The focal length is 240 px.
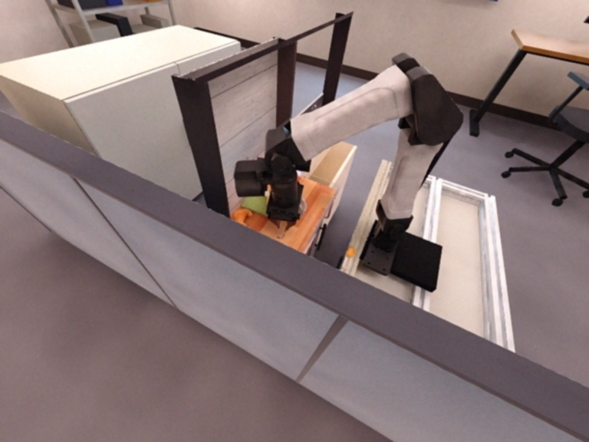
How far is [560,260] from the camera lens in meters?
1.393

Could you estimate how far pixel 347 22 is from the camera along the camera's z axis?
872mm

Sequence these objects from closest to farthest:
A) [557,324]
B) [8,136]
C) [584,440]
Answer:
[584,440]
[8,136]
[557,324]

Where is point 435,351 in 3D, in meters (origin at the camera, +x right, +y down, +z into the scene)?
(0.182, 0.169, 0.309)

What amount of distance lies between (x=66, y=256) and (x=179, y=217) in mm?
1170

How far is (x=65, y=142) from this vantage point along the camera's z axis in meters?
0.520

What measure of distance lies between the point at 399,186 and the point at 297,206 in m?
0.220

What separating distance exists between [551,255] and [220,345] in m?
1.898

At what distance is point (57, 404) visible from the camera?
0.802m

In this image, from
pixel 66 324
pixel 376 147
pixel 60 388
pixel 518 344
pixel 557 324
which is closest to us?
pixel 60 388

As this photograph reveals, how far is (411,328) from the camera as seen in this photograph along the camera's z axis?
32.5 cm

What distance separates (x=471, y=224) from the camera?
850 mm

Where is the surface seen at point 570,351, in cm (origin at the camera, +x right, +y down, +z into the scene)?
(123.2, 57.9, 106.3)

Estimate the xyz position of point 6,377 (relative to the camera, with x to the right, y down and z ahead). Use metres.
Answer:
(-1.009, 0.550, 0.835)

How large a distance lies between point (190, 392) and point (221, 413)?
5.26 inches

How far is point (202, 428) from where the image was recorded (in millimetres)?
795

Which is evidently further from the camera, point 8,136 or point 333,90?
point 333,90

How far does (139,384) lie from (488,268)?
1218mm

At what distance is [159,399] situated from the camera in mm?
834

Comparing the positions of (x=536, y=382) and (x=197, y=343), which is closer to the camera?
(x=536, y=382)

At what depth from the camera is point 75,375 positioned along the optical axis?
85.6 cm

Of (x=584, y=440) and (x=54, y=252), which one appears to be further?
(x=54, y=252)

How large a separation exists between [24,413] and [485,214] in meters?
1.685
